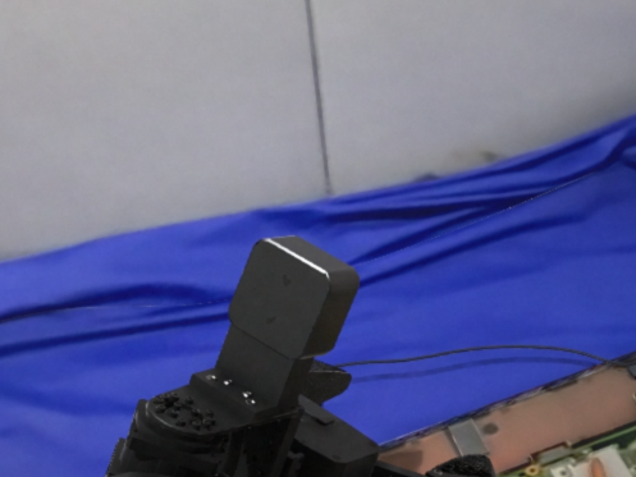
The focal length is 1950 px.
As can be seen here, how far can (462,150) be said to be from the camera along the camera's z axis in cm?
134.3

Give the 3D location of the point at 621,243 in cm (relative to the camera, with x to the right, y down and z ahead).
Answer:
(20.6, 0.4, 132.1)

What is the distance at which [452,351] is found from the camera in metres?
1.246

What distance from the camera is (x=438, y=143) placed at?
133.3 centimetres

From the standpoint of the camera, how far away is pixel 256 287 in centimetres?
91.6

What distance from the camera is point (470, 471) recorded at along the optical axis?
103.9 cm

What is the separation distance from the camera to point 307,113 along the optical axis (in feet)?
4.222

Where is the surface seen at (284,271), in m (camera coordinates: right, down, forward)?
(-0.015, 0.015, 0.908)

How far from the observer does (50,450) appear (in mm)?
1241

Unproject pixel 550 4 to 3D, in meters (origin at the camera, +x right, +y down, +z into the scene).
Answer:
(0.152, -0.153, 1.268)

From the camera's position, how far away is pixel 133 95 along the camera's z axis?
1.243 m

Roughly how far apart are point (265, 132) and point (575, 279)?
22.9 centimetres

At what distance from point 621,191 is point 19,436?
1.439ft

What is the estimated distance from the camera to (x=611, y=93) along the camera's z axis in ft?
4.387
